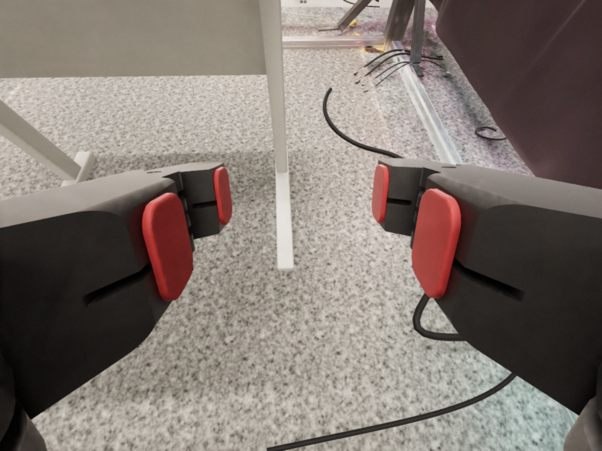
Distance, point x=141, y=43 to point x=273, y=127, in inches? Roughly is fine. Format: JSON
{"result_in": 13}
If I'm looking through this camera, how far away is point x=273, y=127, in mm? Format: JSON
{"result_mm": 677}
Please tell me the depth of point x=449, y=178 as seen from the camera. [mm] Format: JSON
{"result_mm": 80}
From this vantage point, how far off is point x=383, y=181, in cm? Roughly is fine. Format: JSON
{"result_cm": 13}
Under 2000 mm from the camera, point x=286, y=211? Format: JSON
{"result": true}
